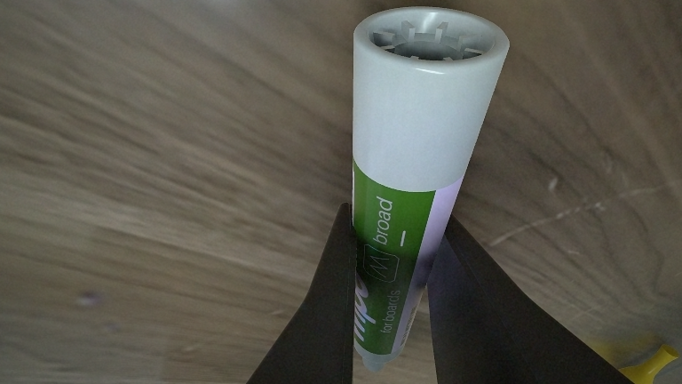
Operator: What depth would a depth sensor at the camera report for point (354, 363)? Measure in mm. Just the number.
Robot: 180
Operator: How far into the scene is point (418, 278), counting from the camera? Measure in mm. Just the number.
Robot: 67
Operator: What's farther from the viewpoint: point (273, 225) or point (316, 85)?
Robot: point (273, 225)
Operator: How far away does point (6, 152) sit from the point where this was shot? Measure in mm. Just the number.
Robot: 71
Operator: What depth does the camera see point (240, 3) at? Measure in mm. Just the number.
Robot: 63
